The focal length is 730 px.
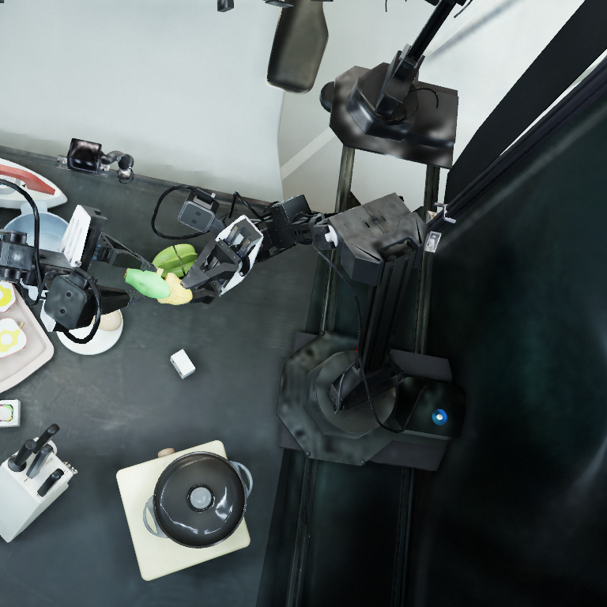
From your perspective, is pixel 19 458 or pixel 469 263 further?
pixel 469 263

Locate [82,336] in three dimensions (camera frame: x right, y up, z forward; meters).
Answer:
(-0.341, -0.051, 1.125)

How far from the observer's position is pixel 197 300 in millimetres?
993

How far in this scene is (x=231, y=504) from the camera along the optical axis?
0.939 m

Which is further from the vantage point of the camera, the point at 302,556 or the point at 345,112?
the point at 345,112

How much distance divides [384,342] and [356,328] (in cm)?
30.2

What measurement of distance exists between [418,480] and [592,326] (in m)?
0.466

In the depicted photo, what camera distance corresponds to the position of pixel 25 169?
1.146 meters

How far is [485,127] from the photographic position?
1212mm

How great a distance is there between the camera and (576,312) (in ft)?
2.915

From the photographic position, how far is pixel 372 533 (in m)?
1.153

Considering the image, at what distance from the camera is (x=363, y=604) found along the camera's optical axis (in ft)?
3.687

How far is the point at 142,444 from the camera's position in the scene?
1.109 m

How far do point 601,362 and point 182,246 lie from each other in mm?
639

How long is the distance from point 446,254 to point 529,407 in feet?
1.063

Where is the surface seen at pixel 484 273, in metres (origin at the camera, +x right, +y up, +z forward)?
(0.261, 0.044, 1.050)

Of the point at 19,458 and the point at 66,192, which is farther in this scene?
the point at 66,192
